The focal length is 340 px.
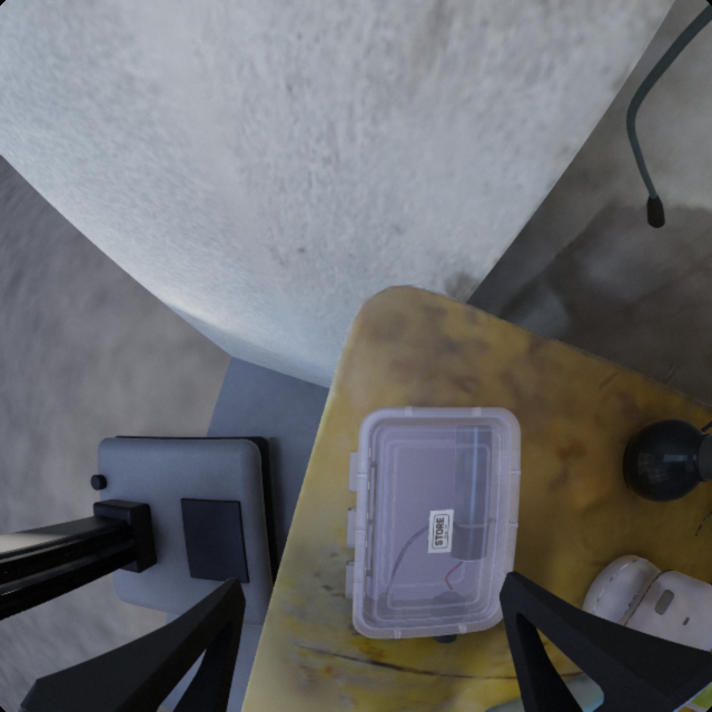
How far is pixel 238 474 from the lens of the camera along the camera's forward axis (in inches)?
27.20

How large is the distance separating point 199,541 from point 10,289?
1542 mm

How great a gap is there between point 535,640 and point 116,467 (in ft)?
3.02

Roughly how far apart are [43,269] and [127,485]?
1.14 meters

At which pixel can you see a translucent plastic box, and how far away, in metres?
[417, 563], 0.124 metres

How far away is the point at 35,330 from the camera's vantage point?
0.98 m

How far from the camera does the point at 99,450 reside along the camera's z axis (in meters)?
0.70

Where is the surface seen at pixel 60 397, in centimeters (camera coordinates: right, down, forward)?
(-107.2, 15.1, 91.9)

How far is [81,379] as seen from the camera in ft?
3.07

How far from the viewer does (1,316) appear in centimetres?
99.9

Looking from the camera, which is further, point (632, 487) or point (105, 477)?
point (105, 477)

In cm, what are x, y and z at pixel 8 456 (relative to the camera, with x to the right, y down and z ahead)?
(-144.0, 41.7, 85.7)

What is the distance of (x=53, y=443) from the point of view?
2.889ft

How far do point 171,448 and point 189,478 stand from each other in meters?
0.08

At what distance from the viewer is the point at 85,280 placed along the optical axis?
3.359 ft

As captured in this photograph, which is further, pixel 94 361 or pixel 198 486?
pixel 94 361

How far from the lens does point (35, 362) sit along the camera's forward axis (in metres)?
0.95

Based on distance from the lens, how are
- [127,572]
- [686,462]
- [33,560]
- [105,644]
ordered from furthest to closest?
[105,644] → [127,572] → [33,560] → [686,462]
